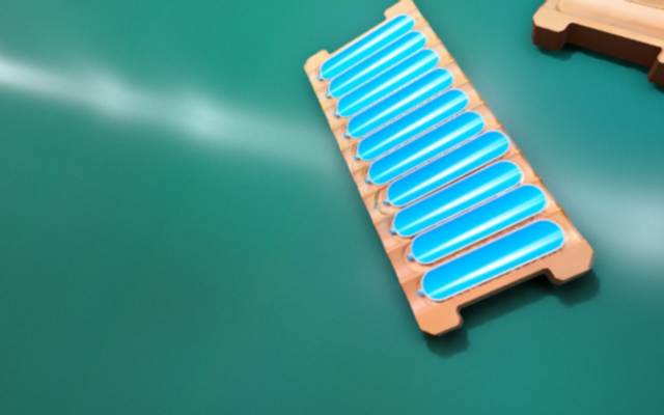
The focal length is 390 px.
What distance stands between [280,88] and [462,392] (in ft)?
0.68

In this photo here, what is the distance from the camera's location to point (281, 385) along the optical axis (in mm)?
194

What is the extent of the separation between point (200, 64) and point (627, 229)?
11.53 inches

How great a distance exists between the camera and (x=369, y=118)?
0.687 feet

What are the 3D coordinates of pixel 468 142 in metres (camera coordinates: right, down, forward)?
(0.064, -0.031, 0.182)

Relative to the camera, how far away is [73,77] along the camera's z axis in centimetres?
37.1

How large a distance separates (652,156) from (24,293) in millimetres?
401

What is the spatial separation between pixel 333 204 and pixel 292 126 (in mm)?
65

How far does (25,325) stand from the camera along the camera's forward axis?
280 millimetres

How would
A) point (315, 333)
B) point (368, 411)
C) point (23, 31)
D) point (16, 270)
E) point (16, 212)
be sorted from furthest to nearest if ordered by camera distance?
1. point (23, 31)
2. point (16, 212)
3. point (16, 270)
4. point (315, 333)
5. point (368, 411)

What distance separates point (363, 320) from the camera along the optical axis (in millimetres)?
189

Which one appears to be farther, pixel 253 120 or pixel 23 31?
pixel 23 31

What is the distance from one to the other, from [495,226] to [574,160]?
5.1 cm

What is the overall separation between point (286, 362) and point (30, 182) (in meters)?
0.30

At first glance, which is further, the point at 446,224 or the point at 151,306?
the point at 151,306

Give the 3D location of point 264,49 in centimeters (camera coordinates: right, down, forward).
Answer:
(-4.9, -11.5, 28.1)

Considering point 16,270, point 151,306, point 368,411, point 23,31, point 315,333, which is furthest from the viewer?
point 23,31

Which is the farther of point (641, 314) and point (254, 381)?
point (254, 381)

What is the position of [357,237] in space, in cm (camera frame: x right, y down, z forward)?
(1.3, 1.6, 20.4)

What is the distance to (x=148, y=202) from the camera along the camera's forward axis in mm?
274

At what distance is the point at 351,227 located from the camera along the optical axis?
0.21 m

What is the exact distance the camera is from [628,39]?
0.17 meters

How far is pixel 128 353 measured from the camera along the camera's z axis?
0.24 metres
